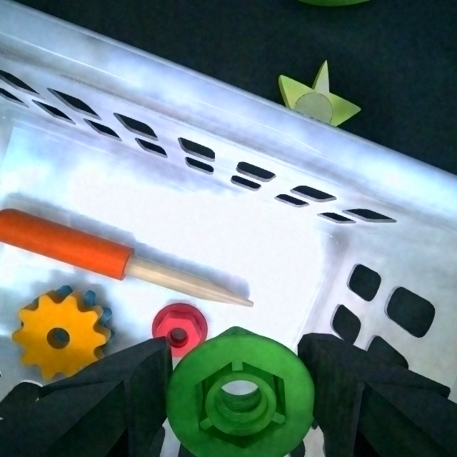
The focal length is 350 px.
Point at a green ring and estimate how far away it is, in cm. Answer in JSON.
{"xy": [193, 409], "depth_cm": 7.9}
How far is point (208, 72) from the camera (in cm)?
20.3
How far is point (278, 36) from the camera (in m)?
0.201
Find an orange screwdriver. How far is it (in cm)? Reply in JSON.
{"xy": [116, 266], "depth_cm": 19.1}
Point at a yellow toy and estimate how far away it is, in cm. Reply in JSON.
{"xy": [41, 333], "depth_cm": 19.7}
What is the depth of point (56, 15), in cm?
19.8
